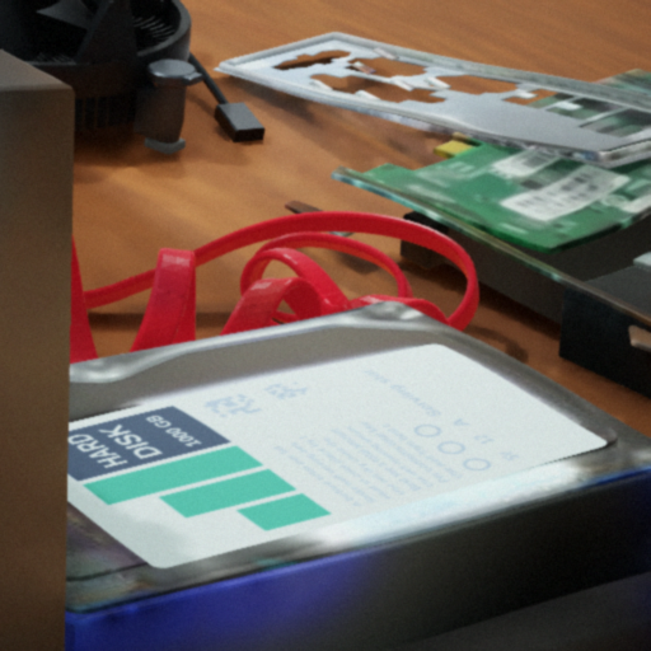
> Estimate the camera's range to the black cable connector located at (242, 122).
77.6 centimetres
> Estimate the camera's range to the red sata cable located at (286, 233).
67.3 centimetres
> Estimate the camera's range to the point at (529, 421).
52.4 centimetres
